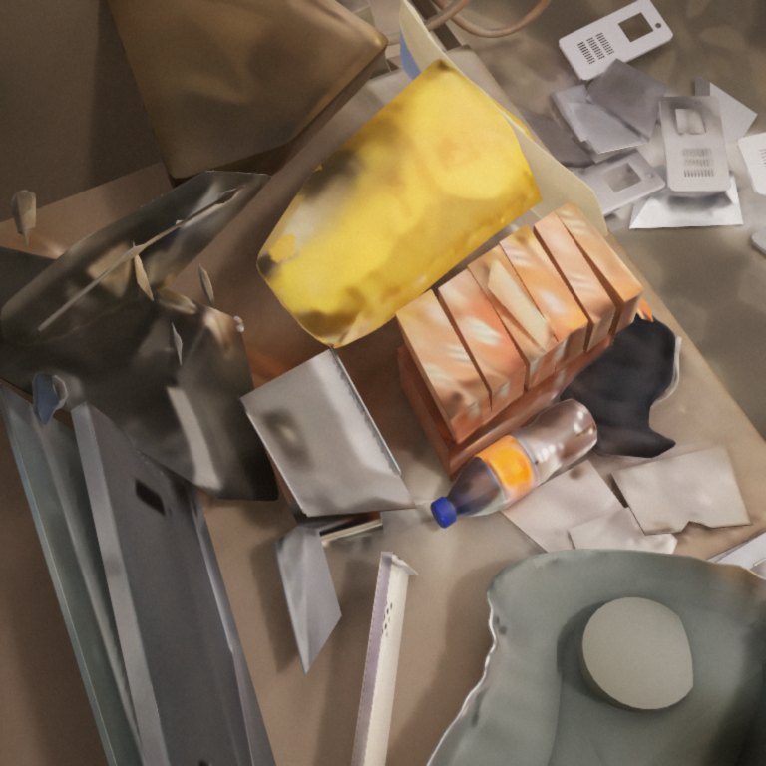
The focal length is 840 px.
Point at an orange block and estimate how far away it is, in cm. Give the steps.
Pixel: (441, 355)
Edges: (412, 301), (477, 427)
Apparent size = √((477 − 412)² + (427 − 301)²) = 142 px
Real size ≈ 13.1 cm
Distance = focal length × real size ÷ apparent size = 840 × 13.1 ÷ 142 = 77.5 cm
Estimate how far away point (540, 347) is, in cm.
74.3
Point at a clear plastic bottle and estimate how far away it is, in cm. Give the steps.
Pixel: (495, 471)
Edges: (451, 507), (591, 414)
Apparent size = √((591 − 451)² + (507 − 414)²) = 168 px
Real size ≈ 16.0 cm
Distance = focal length × real size ÷ apparent size = 840 × 16.0 ÷ 168 = 80.0 cm
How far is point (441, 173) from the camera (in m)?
0.83
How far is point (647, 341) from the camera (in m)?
0.86
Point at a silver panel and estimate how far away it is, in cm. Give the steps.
Pixel: (677, 140)
Edges: (664, 147), (724, 141)
Apparent size = √((724 − 664)² + (147 − 141)²) = 60 px
Real size ≈ 13.9 cm
Distance = focal length × real size ÷ apparent size = 840 × 13.9 ÷ 60 = 194.6 cm
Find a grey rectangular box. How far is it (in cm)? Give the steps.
Pixel: (331, 436)
Edges: (282, 475), (375, 424)
Apparent size = √((375 − 282)² + (475 − 424)²) = 106 px
Real size ≈ 9.3 cm
Distance = focal length × real size ÷ apparent size = 840 × 9.3 ÷ 106 = 73.7 cm
